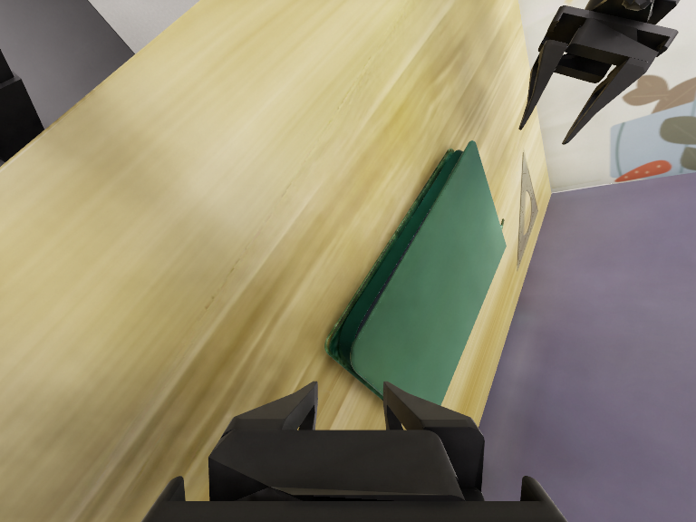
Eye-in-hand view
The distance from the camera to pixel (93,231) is 13.0 centimetres.
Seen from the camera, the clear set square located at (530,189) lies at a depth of 57.5 centimetres.
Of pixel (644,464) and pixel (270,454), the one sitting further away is pixel (644,464).
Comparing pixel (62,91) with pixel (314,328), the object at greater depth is pixel (62,91).
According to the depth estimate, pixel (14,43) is 41.9 centimetres from the camera.
